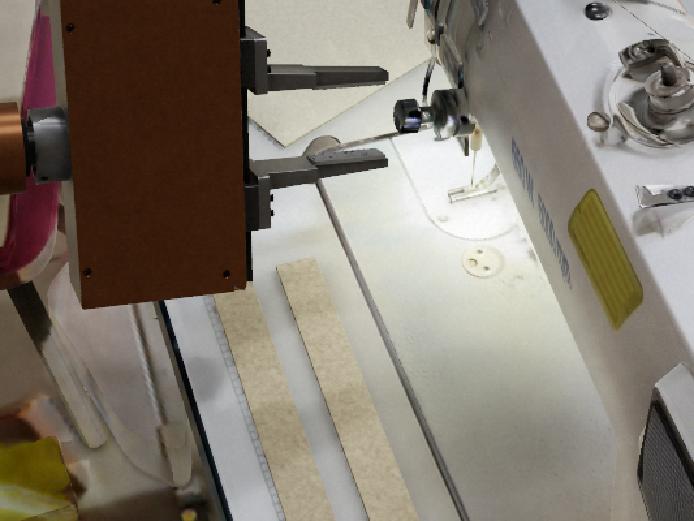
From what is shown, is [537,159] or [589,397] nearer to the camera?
[537,159]

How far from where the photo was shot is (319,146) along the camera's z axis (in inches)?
34.33

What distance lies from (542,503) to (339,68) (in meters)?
0.243

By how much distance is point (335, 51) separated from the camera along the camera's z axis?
92.4 cm

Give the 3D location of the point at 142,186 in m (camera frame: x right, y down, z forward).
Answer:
(-0.098, -0.035, 0.664)

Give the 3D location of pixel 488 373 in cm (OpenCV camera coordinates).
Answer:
(7.7, 6.2, 76.2)

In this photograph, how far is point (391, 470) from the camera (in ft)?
2.362

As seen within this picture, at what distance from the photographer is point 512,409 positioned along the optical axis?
74.7cm

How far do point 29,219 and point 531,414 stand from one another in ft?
2.210

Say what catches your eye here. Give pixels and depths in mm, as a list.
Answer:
- beige flat strip (361,438): 732 mm

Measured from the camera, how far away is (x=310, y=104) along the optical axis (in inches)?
35.05

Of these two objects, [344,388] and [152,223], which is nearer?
[152,223]

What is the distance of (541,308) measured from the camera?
2.596 feet

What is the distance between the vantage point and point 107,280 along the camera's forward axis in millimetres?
674

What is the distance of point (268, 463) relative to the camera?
0.723 metres

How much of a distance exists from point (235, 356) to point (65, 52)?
0.686ft

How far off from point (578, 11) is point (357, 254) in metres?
0.243

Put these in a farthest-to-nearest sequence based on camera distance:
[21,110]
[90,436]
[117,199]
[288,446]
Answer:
[90,436]
[21,110]
[288,446]
[117,199]
